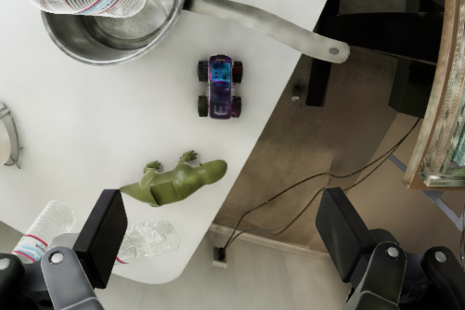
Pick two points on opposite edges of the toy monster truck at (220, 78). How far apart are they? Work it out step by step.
Real span ≈ 7.3 cm
Endpoints: (220, 54), (220, 119)
Span in pixels = 119 - 54 = 65 px
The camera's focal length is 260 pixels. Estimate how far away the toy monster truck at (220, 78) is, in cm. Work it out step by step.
Distance from the camera = focal length * real span / span in pixels = 260 * 7.3 / 65 = 29.2 cm
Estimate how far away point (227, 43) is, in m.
0.30
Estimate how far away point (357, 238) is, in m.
0.07
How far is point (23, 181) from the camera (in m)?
0.39
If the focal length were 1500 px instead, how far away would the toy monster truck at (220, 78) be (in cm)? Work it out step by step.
Distance from the camera = focal length * real span / span in pixels = 1500 * 7.3 / 65 = 168.5 cm
